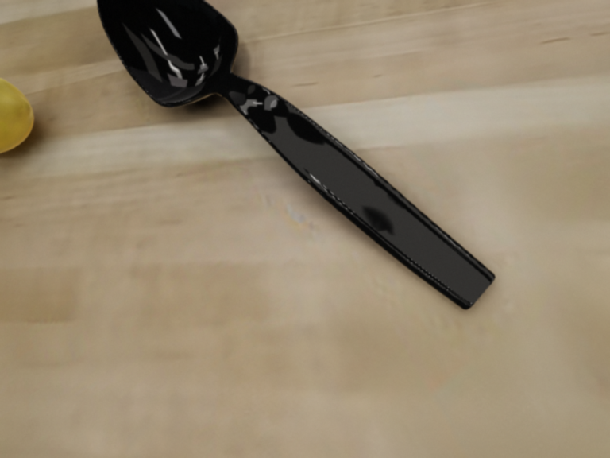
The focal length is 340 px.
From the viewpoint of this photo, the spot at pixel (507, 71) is 15.9 centimeters away.
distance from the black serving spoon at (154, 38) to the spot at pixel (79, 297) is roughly 14.0 centimeters
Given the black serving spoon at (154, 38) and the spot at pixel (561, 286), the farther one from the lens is the black serving spoon at (154, 38).
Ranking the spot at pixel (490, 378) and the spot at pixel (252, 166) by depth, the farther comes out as the spot at pixel (252, 166).
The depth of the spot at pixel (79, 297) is 16.2 centimeters.
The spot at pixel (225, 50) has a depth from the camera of 18.6 centimeters.
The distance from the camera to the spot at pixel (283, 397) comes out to 13.1 centimeters.
